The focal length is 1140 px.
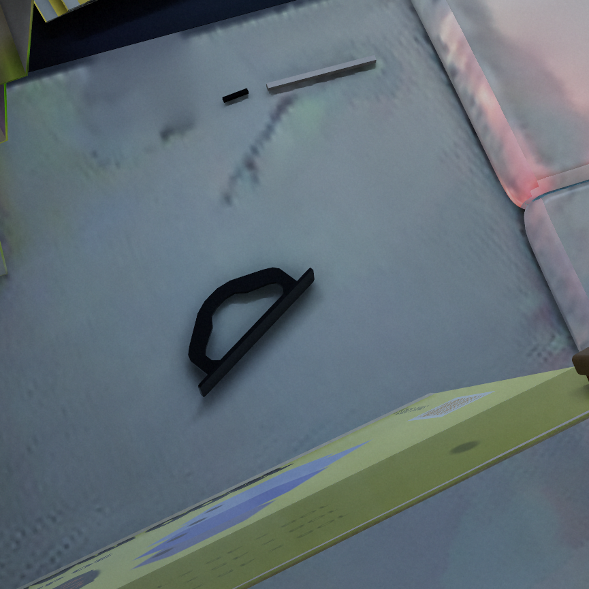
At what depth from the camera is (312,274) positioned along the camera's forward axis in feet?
1.423

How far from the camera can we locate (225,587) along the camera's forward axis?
189 mm

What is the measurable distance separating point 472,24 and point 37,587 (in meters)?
0.281

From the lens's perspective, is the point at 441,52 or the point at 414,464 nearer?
the point at 414,464

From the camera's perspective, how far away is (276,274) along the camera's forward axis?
1.430 ft

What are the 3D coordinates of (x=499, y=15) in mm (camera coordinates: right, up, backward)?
(83, 114, -460)

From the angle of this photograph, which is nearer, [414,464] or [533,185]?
[414,464]

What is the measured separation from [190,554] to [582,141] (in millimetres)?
275

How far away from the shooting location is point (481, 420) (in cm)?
23.3

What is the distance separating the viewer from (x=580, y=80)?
449 mm

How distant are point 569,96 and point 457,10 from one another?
58mm

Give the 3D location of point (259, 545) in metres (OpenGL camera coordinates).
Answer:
(-0.006, -0.046, -0.208)

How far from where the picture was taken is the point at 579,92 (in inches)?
17.60

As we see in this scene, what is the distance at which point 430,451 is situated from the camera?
0.225 m

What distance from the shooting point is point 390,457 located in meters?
0.236

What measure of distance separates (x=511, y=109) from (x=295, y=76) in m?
0.091

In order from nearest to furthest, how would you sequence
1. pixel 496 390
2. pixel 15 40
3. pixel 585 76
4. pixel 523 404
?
pixel 523 404 < pixel 496 390 < pixel 15 40 < pixel 585 76
